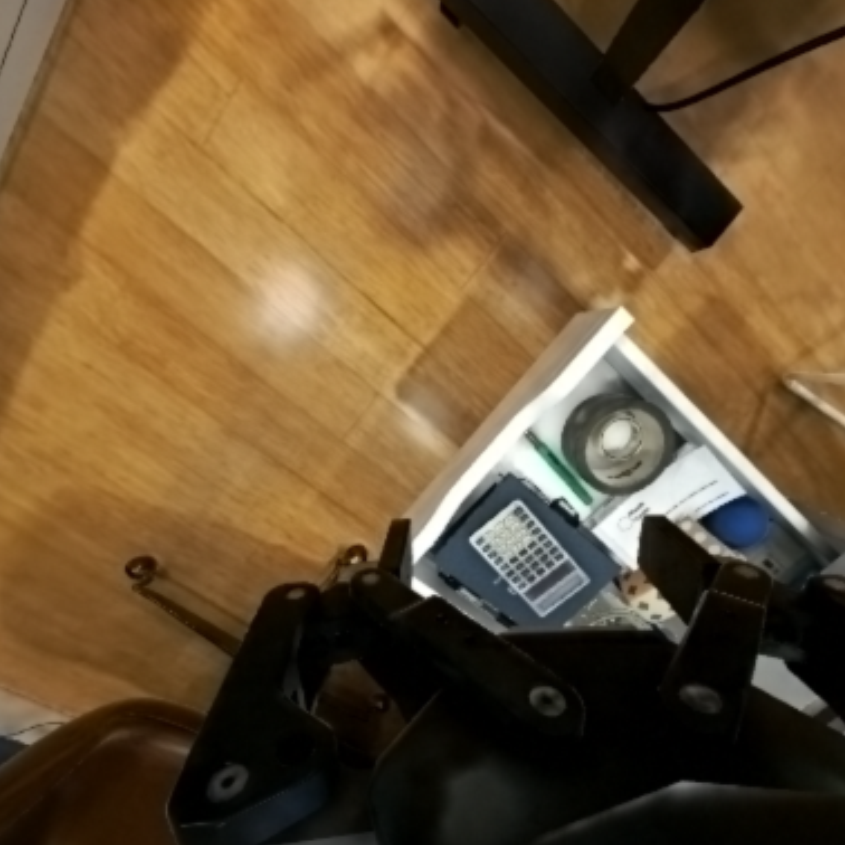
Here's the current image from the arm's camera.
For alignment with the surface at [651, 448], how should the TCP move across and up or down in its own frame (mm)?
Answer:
182 mm right and 41 mm down.
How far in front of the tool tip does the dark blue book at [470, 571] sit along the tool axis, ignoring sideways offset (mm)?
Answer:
Around 248 mm.
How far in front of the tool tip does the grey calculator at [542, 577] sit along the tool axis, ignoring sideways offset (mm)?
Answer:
Around 242 mm.
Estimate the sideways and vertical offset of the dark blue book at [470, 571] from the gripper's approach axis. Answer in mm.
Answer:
2 mm left and 180 mm down.
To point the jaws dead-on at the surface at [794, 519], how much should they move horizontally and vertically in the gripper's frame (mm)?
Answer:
329 mm right and 110 mm down.
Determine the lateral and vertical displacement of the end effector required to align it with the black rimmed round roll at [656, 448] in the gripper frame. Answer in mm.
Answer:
183 mm right and 39 mm down.
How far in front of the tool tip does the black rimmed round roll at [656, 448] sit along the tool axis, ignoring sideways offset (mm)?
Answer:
Around 255 mm.
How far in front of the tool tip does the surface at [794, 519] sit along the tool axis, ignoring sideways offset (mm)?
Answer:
Around 237 mm.
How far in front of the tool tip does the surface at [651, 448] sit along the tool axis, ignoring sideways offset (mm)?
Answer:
Around 263 mm.
